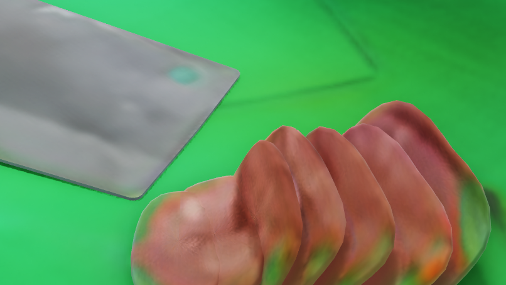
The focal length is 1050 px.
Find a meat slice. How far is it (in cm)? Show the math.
Location: (183, 278)
Opposite edges: (131, 253), (216, 253)
Size in the image = 216 - 131 = 85 px
Physical size ≈ 2.4 cm
Depth = focal length × physical size / size in the image = 1050 × 2.4 / 85 = 29.6 cm
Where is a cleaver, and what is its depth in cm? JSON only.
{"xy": [88, 120], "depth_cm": 34.9}
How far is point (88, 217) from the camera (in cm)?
31.5
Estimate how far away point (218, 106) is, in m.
0.369
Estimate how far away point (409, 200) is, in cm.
29.7
